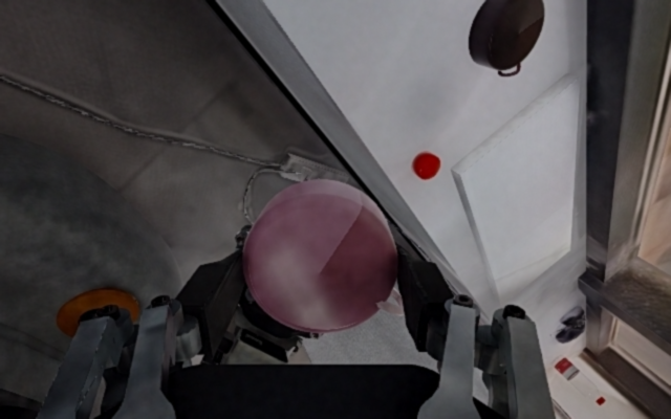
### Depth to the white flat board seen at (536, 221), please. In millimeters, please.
Depth: 580 mm.

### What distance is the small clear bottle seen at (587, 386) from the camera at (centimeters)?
Approximately 131.1 cm.

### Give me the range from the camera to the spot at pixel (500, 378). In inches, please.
About 3.7 in.

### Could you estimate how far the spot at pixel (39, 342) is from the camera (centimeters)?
44.7 cm, roughly.

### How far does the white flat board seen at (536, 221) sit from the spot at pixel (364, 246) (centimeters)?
About 55.5 cm, straight-line.

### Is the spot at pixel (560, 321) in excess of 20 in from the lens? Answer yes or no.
yes

